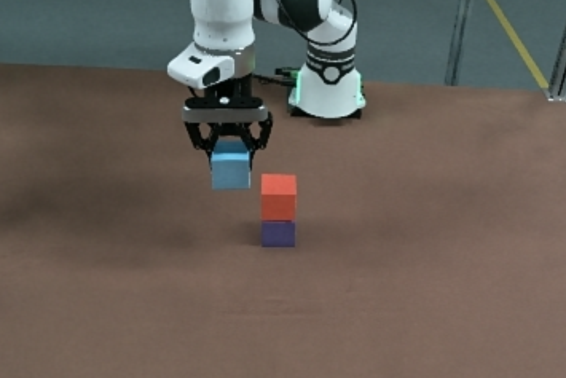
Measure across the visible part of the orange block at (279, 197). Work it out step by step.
Real size ≈ 8.4 cm
Edge pixels: (279, 173), (279, 220)
Apparent size = 220 − 173 = 47 px
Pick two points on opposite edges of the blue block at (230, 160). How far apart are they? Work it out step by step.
Real size ≈ 8.1 cm
Edge pixels: (230, 140), (230, 189)
Apparent size = 189 − 140 = 49 px
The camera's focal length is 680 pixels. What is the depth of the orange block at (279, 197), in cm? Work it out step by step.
Depth = focal length × real size ÷ apparent size = 680 × 8.4 ÷ 47 = 121.5 cm
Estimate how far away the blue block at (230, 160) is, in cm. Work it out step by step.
Depth = focal length × real size ÷ apparent size = 680 × 8.1 ÷ 49 = 112.4 cm
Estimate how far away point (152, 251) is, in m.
1.21
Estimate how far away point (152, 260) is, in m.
1.19
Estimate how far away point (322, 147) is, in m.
1.55
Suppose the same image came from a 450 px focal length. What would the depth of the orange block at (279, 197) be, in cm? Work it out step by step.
Depth = focal length × real size ÷ apparent size = 450 × 8.4 ÷ 47 = 80.4 cm
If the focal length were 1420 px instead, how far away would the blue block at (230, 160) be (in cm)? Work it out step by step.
Depth = focal length × real size ÷ apparent size = 1420 × 8.1 ÷ 49 = 234.7 cm
